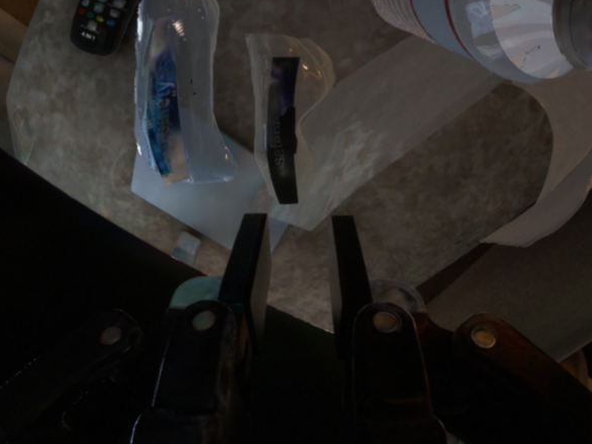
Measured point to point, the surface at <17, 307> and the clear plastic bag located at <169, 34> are 17.2 centimetres apart.
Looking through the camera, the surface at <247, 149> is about 27.6 centimetres away.
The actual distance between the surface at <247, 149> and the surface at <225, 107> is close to 4.3 centimetres.
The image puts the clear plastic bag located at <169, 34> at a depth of 16.0 centimetres.
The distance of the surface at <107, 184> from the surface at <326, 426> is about 30.1 centimetres.
